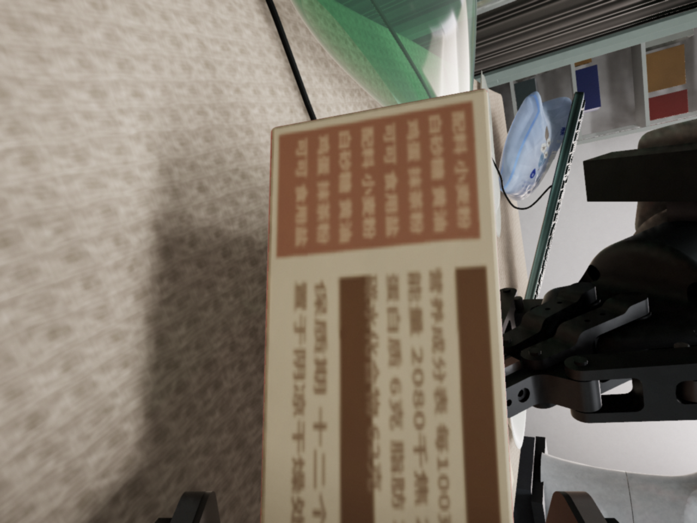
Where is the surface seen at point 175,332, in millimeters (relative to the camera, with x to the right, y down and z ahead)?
(-54, 22, 129)

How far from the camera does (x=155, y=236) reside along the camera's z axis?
0.412 ft

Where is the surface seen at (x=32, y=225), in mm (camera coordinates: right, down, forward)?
(-75, -9, 98)

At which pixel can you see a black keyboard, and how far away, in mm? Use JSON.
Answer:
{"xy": [544, 244], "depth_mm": 691}

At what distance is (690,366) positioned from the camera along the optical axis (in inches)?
5.89

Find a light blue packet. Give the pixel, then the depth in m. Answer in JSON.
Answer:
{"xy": [538, 135], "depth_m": 0.677}

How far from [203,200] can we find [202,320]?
0.136 ft

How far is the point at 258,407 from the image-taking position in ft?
0.516

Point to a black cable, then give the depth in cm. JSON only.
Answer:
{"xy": [290, 55], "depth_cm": 19.2}

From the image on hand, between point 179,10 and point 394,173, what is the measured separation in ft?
0.354

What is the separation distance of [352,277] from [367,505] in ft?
0.152

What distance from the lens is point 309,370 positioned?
89 millimetres

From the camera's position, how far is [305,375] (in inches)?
3.49

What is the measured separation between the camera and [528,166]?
2.244 ft

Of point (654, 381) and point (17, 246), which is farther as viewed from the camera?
point (654, 381)

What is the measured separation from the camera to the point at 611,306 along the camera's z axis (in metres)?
0.192

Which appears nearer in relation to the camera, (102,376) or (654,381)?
(102,376)

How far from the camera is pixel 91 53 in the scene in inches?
4.48

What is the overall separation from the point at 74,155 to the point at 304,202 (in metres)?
0.064

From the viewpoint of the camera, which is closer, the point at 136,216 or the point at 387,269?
the point at 387,269
